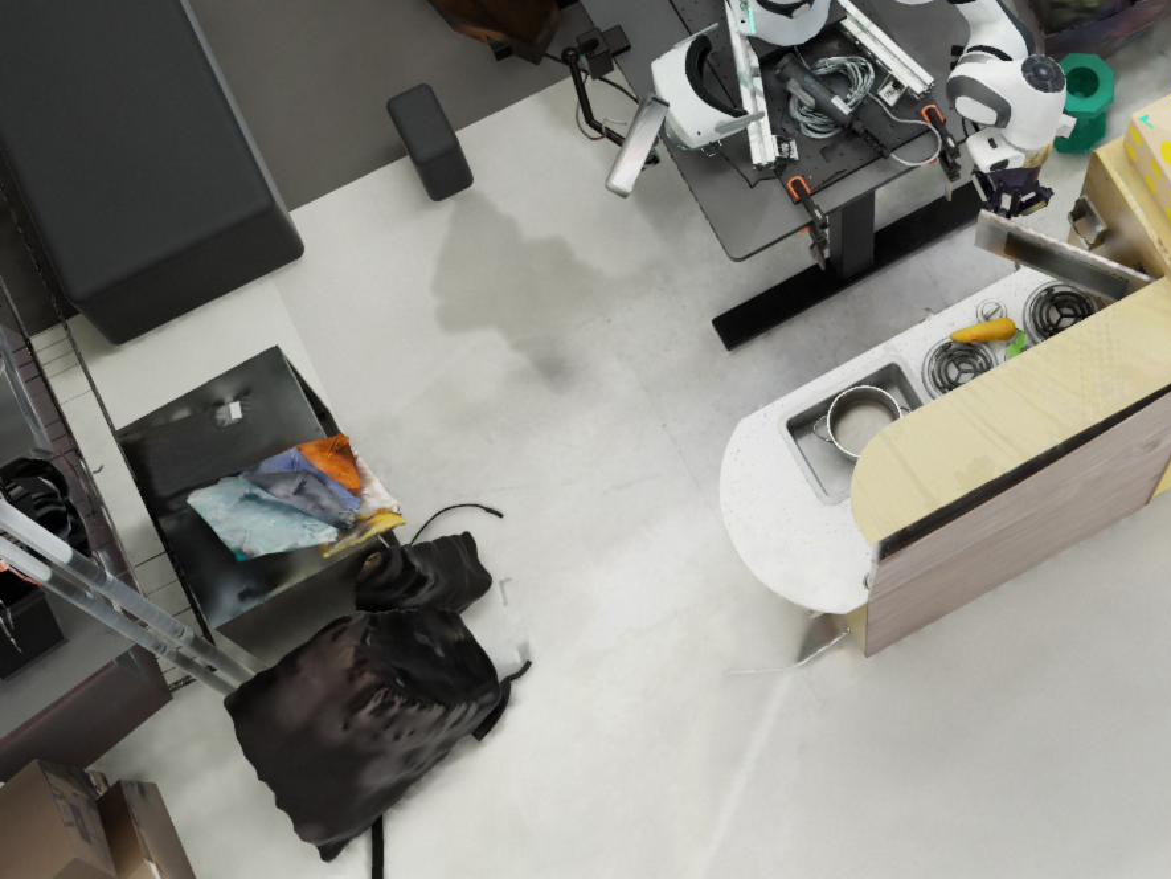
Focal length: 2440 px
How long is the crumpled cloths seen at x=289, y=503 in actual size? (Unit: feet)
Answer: 1.0
